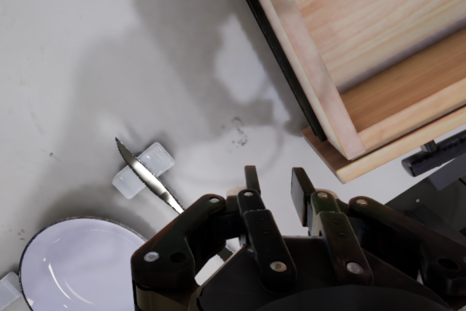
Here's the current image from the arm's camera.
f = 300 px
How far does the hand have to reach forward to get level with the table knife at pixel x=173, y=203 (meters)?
0.126 meters

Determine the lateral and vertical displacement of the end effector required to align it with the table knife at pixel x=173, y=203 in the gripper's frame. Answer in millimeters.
left 94 millimeters and down 91 millimeters

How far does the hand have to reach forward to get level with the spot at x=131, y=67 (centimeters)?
14.2 centimeters

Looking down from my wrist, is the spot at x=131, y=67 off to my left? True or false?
true

